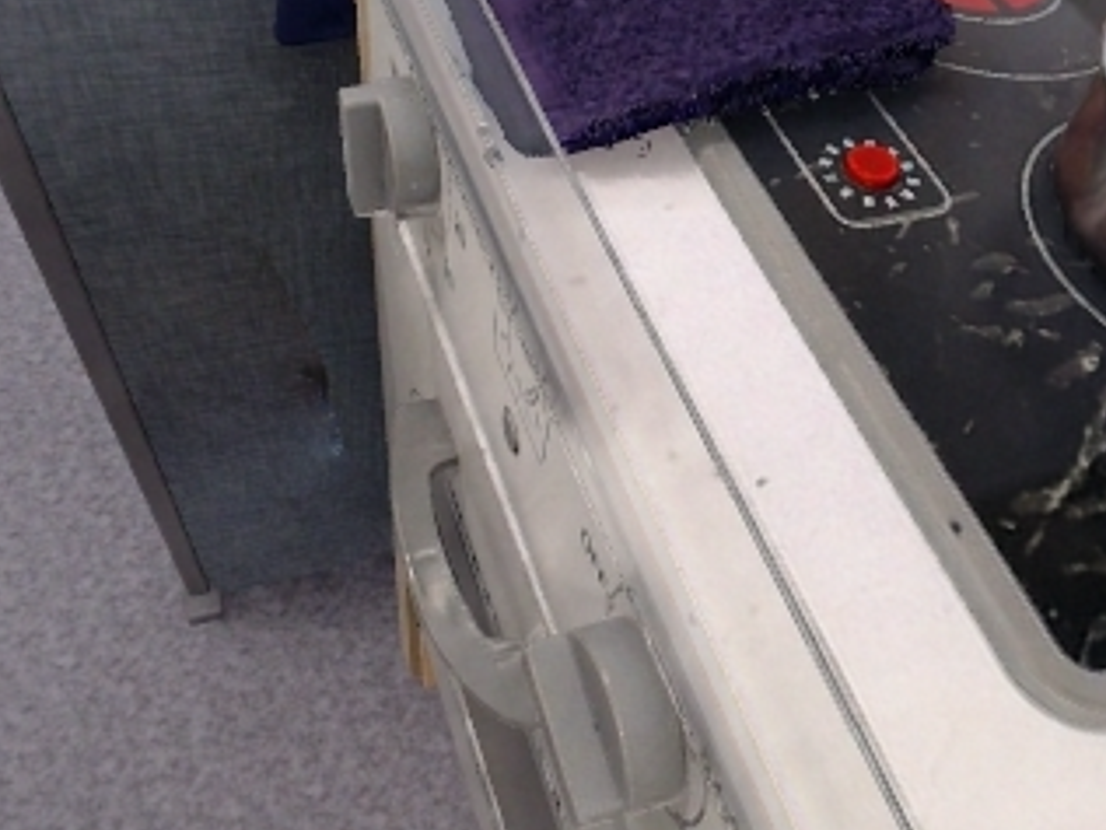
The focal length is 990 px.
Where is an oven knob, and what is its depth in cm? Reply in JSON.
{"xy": [390, 145], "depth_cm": 27.6}
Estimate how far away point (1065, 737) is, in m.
0.15
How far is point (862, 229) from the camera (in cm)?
20.3
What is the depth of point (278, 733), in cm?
77.0
